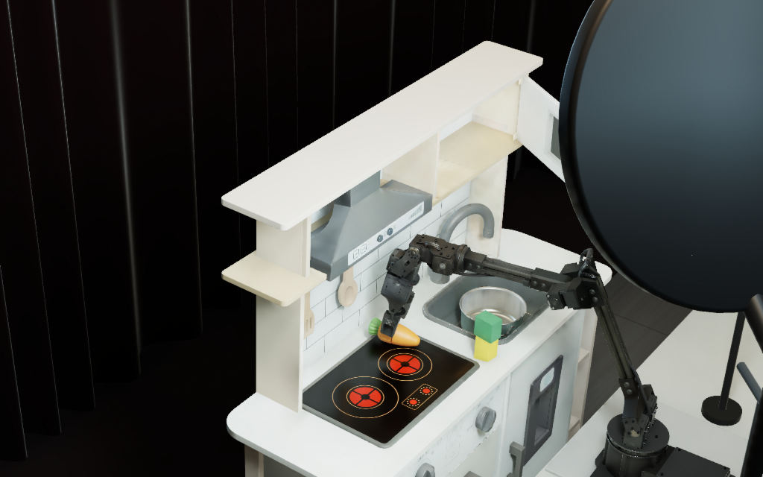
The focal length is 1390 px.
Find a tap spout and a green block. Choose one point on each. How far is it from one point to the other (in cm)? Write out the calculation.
Tap spout: at (458, 214), depth ≈ 249.7 cm
Green block: at (492, 325), depth ≈ 230.5 cm
Difference in the image plane ≈ 19.3 cm
Depth difference = 249.7 - 230.5 = 19.2 cm
Distance = √(difference in the image plane² + depth difference²) = √(19.3² + 19.2²) = 27.2 cm
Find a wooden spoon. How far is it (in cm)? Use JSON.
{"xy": [350, 293], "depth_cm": 231.6}
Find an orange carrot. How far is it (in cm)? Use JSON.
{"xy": [406, 340], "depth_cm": 235.3}
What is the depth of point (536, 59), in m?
2.438
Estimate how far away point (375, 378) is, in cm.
229.3
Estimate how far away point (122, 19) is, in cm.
279.8
